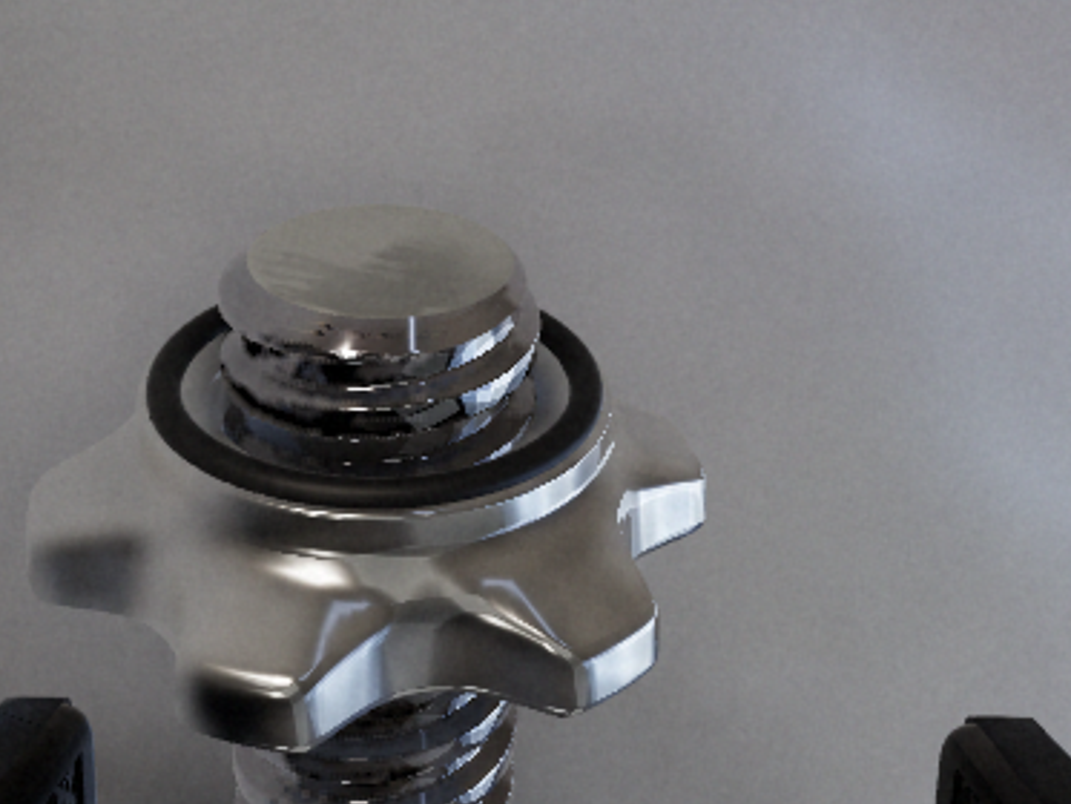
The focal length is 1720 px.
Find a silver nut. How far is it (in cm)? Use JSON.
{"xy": [397, 561], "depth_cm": 11.9}
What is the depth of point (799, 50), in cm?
20.0
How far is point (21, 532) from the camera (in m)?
0.178
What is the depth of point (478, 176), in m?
0.186
